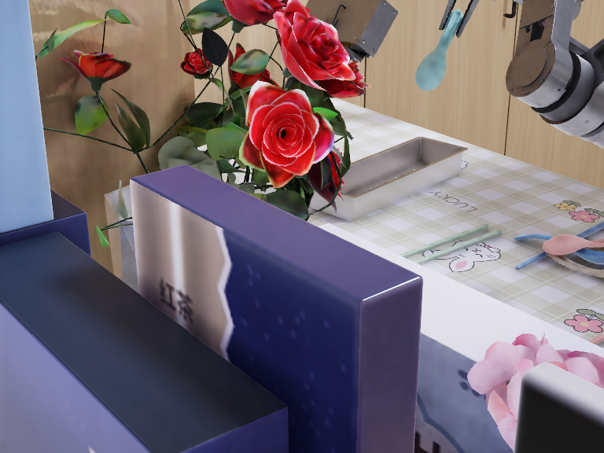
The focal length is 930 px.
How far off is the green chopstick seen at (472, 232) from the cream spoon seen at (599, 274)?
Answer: roughly 18.7cm
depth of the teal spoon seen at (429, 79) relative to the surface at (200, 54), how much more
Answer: roughly 33.0cm
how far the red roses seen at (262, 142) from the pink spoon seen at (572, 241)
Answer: roughly 59.0cm
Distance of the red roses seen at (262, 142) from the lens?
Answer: roughly 71.2cm
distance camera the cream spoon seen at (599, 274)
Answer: roughly 112.0cm
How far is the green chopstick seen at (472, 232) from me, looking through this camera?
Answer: roughly 124.4cm
